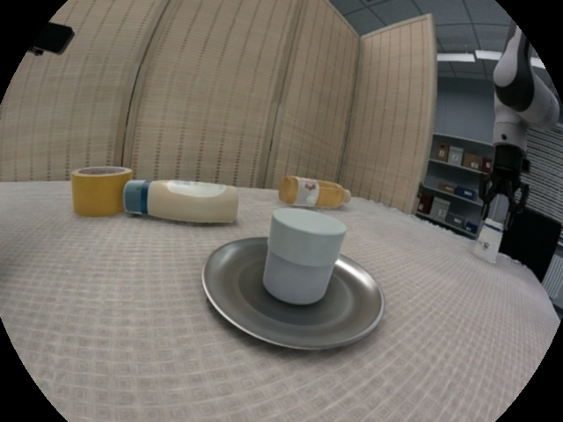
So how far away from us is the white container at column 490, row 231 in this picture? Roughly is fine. 0.27 m.
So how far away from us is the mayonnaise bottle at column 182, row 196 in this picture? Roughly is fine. 0.22 m.
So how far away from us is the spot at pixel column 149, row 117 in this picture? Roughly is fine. 0.44 m.
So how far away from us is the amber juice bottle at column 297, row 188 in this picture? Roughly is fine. 0.41 m.
